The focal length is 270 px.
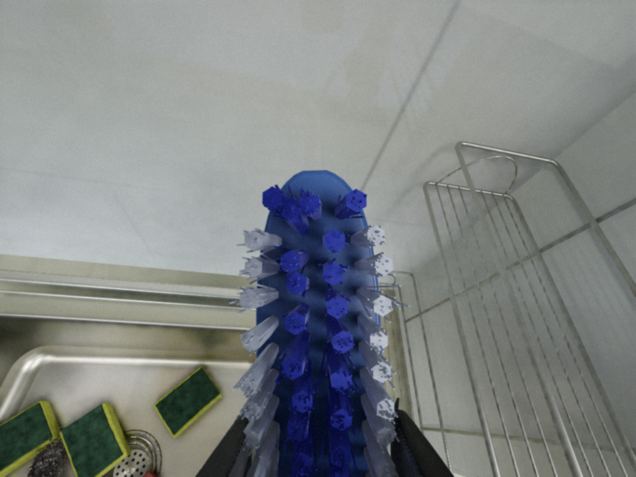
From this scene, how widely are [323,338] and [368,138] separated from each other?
17.6cm

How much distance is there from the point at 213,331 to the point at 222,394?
0.646ft

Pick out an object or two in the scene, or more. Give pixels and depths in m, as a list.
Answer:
- steel wool scrubber [48, 459]: 0.417 m
- wire rack [542, 383]: 0.126 m

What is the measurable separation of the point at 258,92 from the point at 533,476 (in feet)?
1.214

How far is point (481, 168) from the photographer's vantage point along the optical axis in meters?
0.248

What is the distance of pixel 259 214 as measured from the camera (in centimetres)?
31.0

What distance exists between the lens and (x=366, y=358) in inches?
3.25

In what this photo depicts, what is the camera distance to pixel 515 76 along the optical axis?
0.590 ft

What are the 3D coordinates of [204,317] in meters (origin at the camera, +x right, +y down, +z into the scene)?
(-0.174, 0.120, 0.419)

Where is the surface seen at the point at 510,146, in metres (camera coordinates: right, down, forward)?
(0.160, -0.077, 0.227)

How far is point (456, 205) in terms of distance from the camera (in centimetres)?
29.3

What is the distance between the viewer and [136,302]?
41.0 cm

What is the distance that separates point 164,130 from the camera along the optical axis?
217 mm

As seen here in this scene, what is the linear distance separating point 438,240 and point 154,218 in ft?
0.997

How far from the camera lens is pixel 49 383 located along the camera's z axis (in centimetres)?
49.1

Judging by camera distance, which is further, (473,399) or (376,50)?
(473,399)

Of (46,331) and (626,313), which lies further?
(46,331)

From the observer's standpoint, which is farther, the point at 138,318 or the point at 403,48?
the point at 138,318
